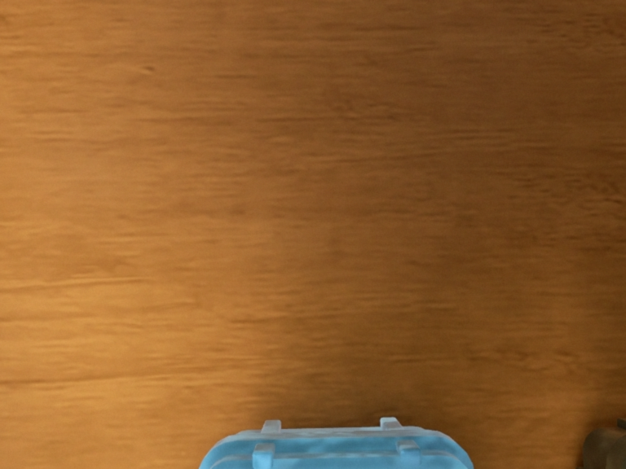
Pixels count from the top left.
pixel x=253, y=454 camera depth (centimetres) = 16.0
depth to pixel x=403, y=454 (centimetres) = 16.0
pixel x=442, y=459 depth (from camera) (centimetres) = 16.1
closest between pixel x=610, y=431 and pixel x=325, y=436 = pixel x=325, y=436
